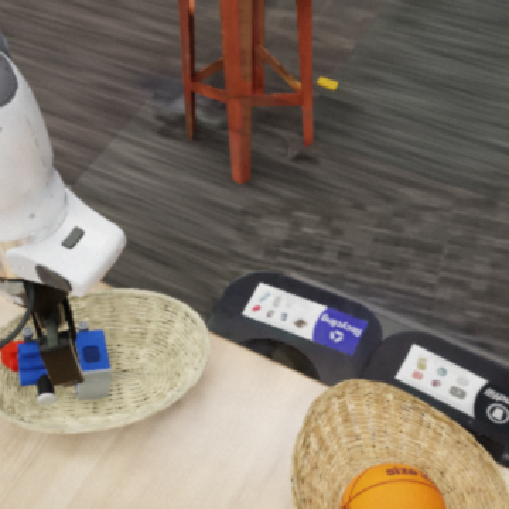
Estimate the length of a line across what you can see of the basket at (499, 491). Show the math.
Physical size ≈ 16.1 cm
Edges: (294, 443), (480, 443)
Apparent size = 480 - 294 = 186 px
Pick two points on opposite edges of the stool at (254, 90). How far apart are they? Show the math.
Physical size ≈ 36.4 cm
Edges: (183, 92), (312, 90)
Apparent size = √((312 - 183)² + (92 - 90)²) = 129 px
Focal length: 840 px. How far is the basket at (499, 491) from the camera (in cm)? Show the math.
Distance from the camera = focal length × physical size / apparent size = 840 × 16.1 / 186 = 72.7 cm
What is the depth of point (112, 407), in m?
0.854
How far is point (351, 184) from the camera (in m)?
2.368
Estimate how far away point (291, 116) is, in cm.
257.1
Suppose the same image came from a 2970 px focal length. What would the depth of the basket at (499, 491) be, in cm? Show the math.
Distance from the camera = focal length × physical size / apparent size = 2970 × 16.1 / 186 = 257.1 cm
